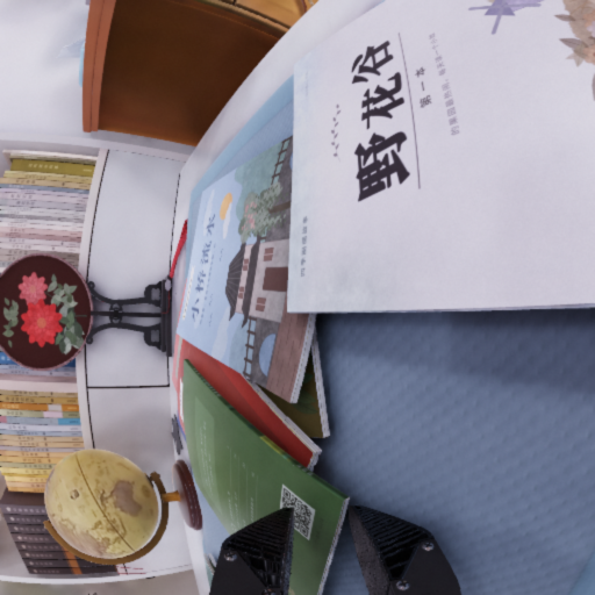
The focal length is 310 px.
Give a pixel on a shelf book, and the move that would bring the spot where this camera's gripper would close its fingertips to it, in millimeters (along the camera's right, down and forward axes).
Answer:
(4,451), offset (-623, 205, 230)

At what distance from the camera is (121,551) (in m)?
0.30

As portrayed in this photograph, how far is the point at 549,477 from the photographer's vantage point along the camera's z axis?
66 mm

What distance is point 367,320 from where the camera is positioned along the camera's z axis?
14.4 centimetres

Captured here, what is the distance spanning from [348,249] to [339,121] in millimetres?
66

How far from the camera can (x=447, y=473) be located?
0.327 ft

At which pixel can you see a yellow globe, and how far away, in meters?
[81,515], 0.280 meters

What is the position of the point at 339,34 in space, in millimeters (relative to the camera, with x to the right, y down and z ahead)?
(25, -154, 132)

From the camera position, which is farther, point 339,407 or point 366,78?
point 339,407

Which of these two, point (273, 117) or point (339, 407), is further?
point (273, 117)

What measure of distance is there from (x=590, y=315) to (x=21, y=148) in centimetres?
83.4

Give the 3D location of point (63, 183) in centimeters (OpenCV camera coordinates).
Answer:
(-49.3, -24.1, 48.2)

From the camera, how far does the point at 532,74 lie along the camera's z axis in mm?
52

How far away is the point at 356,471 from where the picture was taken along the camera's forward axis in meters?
0.14

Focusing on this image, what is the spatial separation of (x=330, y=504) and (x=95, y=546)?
0.44 metres

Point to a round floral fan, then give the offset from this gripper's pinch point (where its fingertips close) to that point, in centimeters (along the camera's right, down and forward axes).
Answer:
(52, 305), offset (-44.8, -10.2, 28.6)

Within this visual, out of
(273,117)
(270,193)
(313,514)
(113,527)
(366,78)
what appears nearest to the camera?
(366,78)

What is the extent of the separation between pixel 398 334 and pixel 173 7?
0.44 meters

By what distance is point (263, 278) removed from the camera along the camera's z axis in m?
0.20

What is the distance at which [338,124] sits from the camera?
0.424ft
